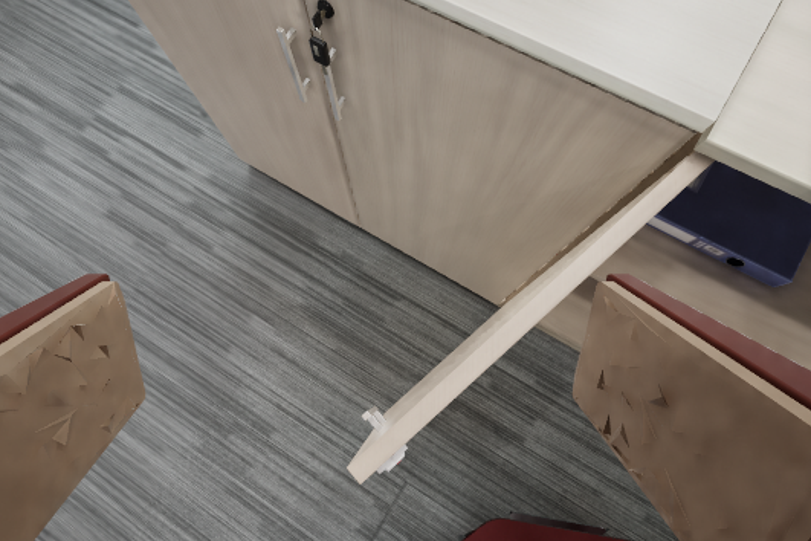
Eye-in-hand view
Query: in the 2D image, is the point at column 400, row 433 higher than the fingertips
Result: Nope.
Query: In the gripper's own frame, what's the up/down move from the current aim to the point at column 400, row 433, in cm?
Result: Should be 21.1cm down.
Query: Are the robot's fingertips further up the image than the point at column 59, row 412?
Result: Yep.
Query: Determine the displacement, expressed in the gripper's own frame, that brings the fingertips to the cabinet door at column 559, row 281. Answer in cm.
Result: Shift 17.3cm right, 9.7cm down and 29.0cm forward.
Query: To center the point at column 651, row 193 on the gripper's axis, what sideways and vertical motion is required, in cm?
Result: Move 26.0cm right and 2.7cm down.
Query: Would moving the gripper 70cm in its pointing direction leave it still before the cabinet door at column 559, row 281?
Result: Nope.
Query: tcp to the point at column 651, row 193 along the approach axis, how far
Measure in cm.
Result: Around 32.9cm to go.
